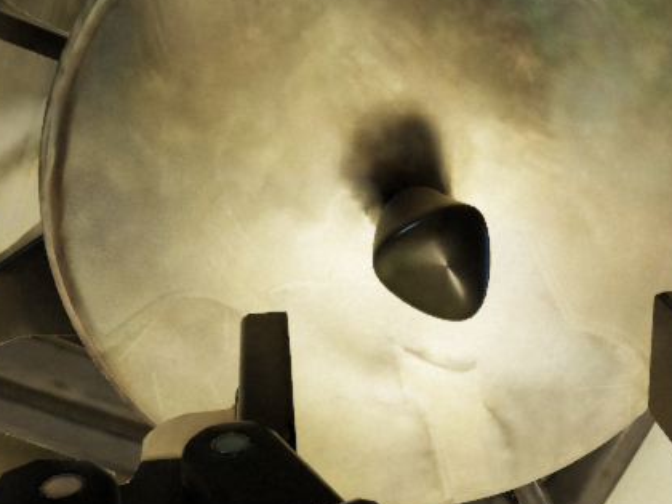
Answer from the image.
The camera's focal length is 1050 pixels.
Input: Is the spot at <645, 296> more than 400 mm from where the picture was taken?
Output: Nope.
Input: I'd like the distance from the camera to the spot at <468, 333>. I need it in mm. Reply in plain English.
Output: In this image, the depth of the spot at <468, 333> is roughly 227 mm.
Input: Is the spot at <669, 194> less than 100 mm from the camera?
Output: Nope.
Input: I want to know how far the spot at <400, 191> is from the camera. I need it in mm. Reply in plain English.
Output: Seen from the camera, the spot at <400, 191> lies at a depth of 212 mm.
